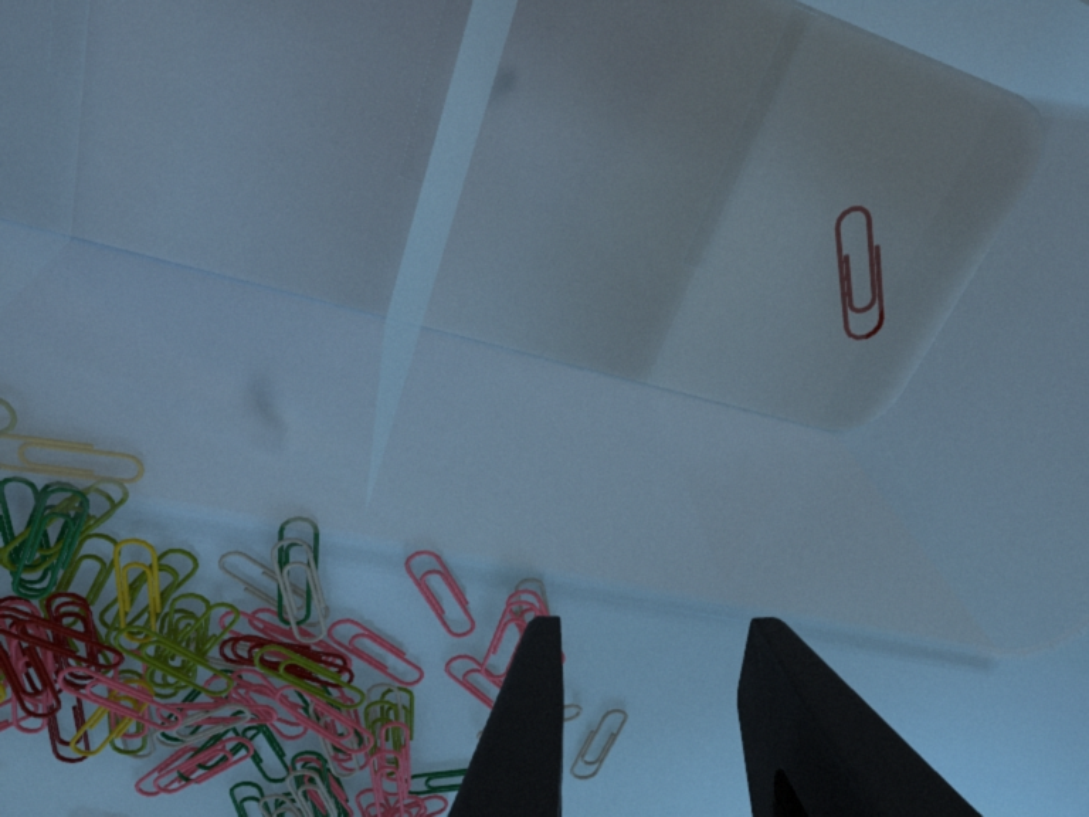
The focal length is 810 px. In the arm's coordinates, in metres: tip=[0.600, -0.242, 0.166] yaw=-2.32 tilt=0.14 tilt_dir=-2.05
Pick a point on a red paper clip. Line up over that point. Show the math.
Red paper clip: pixel (67, 654)
Spot straight below the gripper: (551, 351)
Gap right in the picture ≈ -0.104 m
Gap up in the picture ≈ -0.060 m
Picture right, in the arm's axes = (cos(yaw), sin(yaw)) = (cos(-2.32), sin(-2.32)) = (-0.681, -0.732)
Picture up, in the arm's axes = (-sin(yaw), cos(yaw)) = (0.732, -0.681)
Move = gap right * picture right + gap up * picture up = -0.104 * (-0.681, -0.732) + (-0.060) * (0.732, -0.681) = (0.027, 0.117) m
Goal = tip + move = (0.600, -0.242) + (0.027, 0.117) = (0.627, -0.125) m
Length of the move = sqrt(0.027^2 + 0.117^2) = 0.120 m
Already lined up (within 0.02 m)? 0.120 >= 0.02, so no
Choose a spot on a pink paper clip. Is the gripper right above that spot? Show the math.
Pink paper clip: pixel (217, 769)
Spot straight below the gripper: (551, 351)
Gap right in the picture ≈ -0.083 m
Gap up in the picture ≈ -0.106 m
Picture right, in the arm's axes = (cos(yaw), sin(yaw)) = (cos(-2.32), sin(-2.32)) = (-0.681, -0.732)
Picture up, in the arm's axes = (-sin(yaw), cos(yaw)) = (0.732, -0.681)
Move = gap right * picture right + gap up * picture up = -0.083 * (-0.681, -0.732) + (-0.106) * (0.732, -0.681) = (-0.021, 0.133) m
Goal = tip + move = (0.600, -0.242) + (-0.021, 0.133) = (0.579, -0.109) m
Length of the move = sqrt((-0.021)^2 + 0.133^2) = 0.135 m
Lined up (within 0.02 m)? 0.135 >= 0.02, so no
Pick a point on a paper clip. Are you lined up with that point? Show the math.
Paper clip: pixel (223, 726)
Spot straight below the gripper: (551, 351)
Gap right in the picture ≈ -0.078 m
Gap up in the picture ≈ -0.089 m
Picture right, in the arm's axes = (cos(yaw), sin(yaw)) = (cos(-2.32), sin(-2.32)) = (-0.681, -0.732)
Picture up, in the arm's axes = (-sin(yaw), cos(yaw)) = (0.732, -0.681)
Move = gap right * picture right + gap up * picture up = -0.078 * (-0.681, -0.732) + (-0.089) * (0.732, -0.681) = (-0.012, 0.118) m
Goal = tip + move = (0.600, -0.242) + (-0.012, 0.118) = (0.588, -0.124) m
Length of the move = sqrt((-0.012)^2 + 0.118^2) = 0.119 m
Lined up (within 0.02 m)? 0.119 >= 0.02, so no
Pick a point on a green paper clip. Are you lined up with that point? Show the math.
Green paper clip: pixel (21, 560)
Spot straight below the gripper: (551, 351)
Gap right in the picture ≈ -0.105 m
Gap up in the picture ≈ -0.034 m
Picture right, in the arm's axes = (cos(yaw), sin(yaw)) = (cos(-2.32), sin(-2.32)) = (-0.681, -0.732)
Picture up, in the arm's axes = (-sin(yaw), cos(yaw)) = (0.732, -0.681)
Move = gap right * picture right + gap up * picture up = -0.105 * (-0.681, -0.732) + (-0.034) * (0.732, -0.681) = (0.047, 0.100) m
Goal = tip + move = (0.600, -0.242) + (0.047, 0.100) = (0.647, -0.142) m
Length of the move = sqrt(0.047^2 + 0.100^2) = 0.110 m
Lined up (within 0.02 m)? 0.110 >= 0.02, so no
